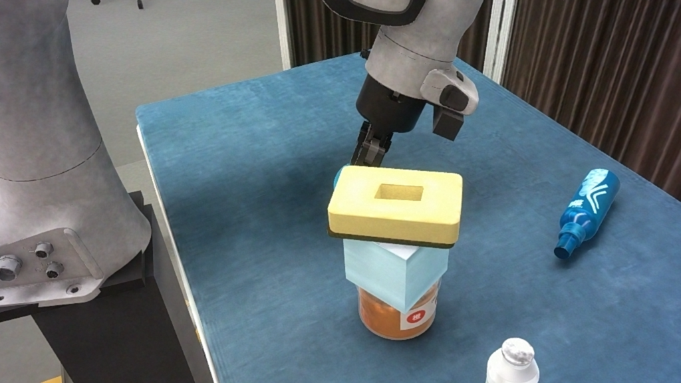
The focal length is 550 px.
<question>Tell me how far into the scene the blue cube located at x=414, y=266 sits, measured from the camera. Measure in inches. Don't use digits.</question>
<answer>Eighteen inches.</answer>
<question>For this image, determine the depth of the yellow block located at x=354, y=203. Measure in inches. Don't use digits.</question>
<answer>Eighteen inches.</answer>
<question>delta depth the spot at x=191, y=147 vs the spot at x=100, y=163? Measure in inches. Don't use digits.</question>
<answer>Ten inches.</answer>
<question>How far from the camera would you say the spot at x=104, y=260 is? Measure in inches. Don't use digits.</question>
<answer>Twenty-four inches.</answer>
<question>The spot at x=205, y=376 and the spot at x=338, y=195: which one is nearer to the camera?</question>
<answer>The spot at x=338, y=195.</answer>
